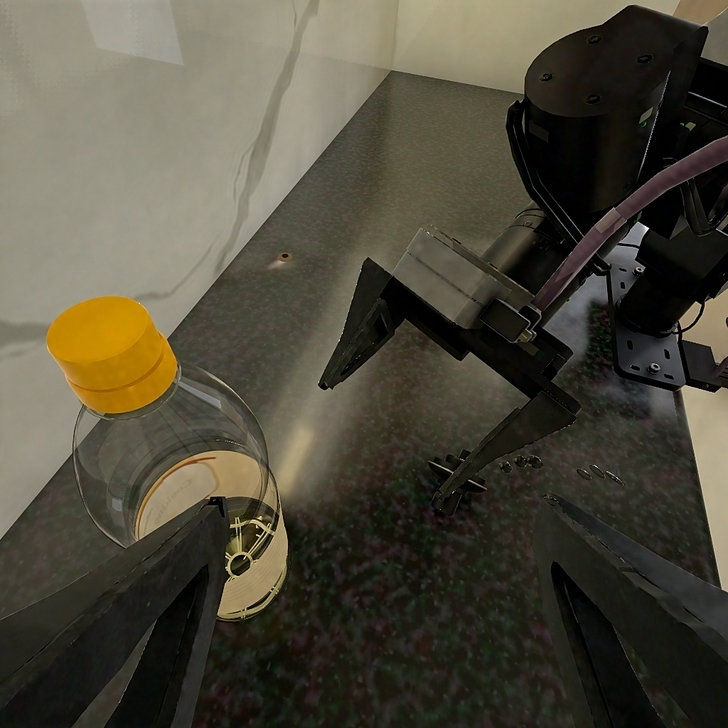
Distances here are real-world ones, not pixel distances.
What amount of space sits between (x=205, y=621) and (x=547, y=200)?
0.752 ft

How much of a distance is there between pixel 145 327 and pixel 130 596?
0.292ft

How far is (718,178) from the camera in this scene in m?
0.232

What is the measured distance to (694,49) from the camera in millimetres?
182

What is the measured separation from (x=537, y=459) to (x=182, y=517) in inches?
15.91

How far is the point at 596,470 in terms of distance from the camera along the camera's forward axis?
425mm

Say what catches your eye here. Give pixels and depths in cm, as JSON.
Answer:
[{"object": "yellow bottle cap", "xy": [88, 330], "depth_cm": 12.7}]

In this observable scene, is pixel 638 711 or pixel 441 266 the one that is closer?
pixel 638 711

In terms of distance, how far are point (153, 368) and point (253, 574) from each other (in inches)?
6.35

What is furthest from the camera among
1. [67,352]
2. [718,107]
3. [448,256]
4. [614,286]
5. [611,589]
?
[614,286]

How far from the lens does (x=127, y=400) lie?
0.438 feet

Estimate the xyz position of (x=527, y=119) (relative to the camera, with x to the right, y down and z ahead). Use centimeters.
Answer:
(7.6, -11.4, 19.9)

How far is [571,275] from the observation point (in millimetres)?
168

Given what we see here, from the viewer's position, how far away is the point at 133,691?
0.246 feet

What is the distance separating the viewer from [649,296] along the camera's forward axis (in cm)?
47.3

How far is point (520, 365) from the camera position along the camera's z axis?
0.710ft

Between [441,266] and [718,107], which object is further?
[718,107]

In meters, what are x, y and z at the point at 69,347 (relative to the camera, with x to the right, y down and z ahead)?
(-0.085, -0.005, 0.123)
